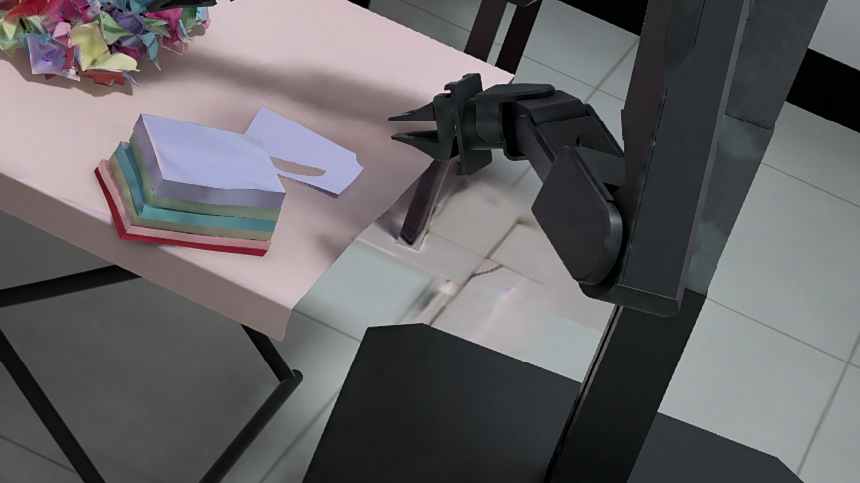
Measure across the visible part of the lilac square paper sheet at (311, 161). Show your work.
Real size ~ 13.9 cm
Endpoints: (248, 128), (351, 182)
Apparent size = sqrt((351 - 248)**2 + (182 - 128)**2) = 116 px
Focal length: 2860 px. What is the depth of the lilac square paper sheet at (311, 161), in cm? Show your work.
Depth = focal length * real size / apparent size = 2860 * 13.9 / 116 = 342.7 cm
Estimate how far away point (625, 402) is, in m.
3.200
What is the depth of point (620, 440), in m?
3.220
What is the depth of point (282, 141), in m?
3.362
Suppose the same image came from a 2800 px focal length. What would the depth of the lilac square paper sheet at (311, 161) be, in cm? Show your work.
Depth = focal length * real size / apparent size = 2800 * 13.9 / 116 = 335.5 cm
